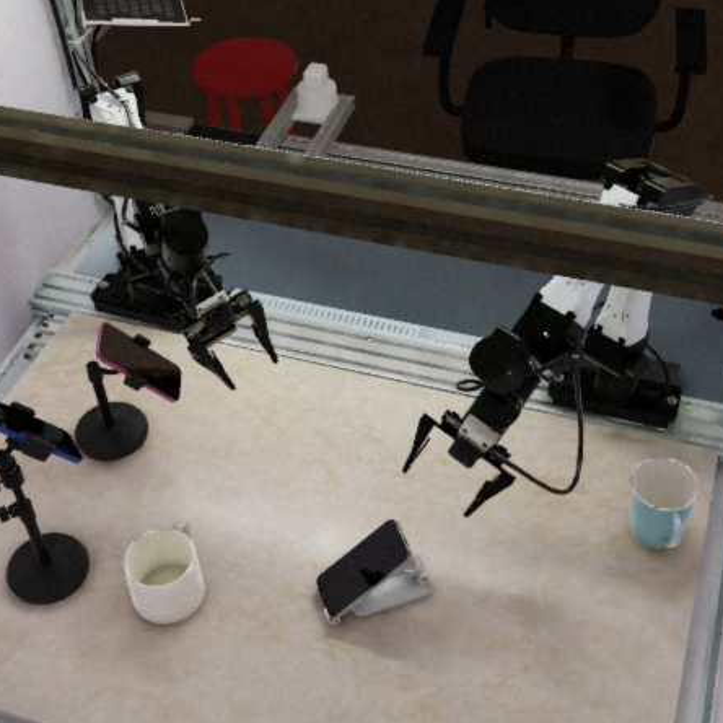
Roughly how far is the tall black phone stand at <43, 575> from the purple phone at <126, 349> in the actual scene (centimeters)? Format: JSON Answer: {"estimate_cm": 34}
What's the length of the vector from the mug at <153, 556> to the blue phone at <8, 416> (centimeters)? Format: JSON Answer: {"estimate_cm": 30}
Find the depth of the purple phone at <126, 349>. In centimeters, please. Format: JSON Answer: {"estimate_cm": 168}
camera to the blue phone at <8, 416> distance pls
In centimeters, please. Format: JSON Answer: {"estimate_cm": 143}
Calculate the distance from the spot at pixel <507, 648> to the spot at pixel <122, 486>. In centimeters, please. Format: JSON Answer: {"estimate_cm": 62}
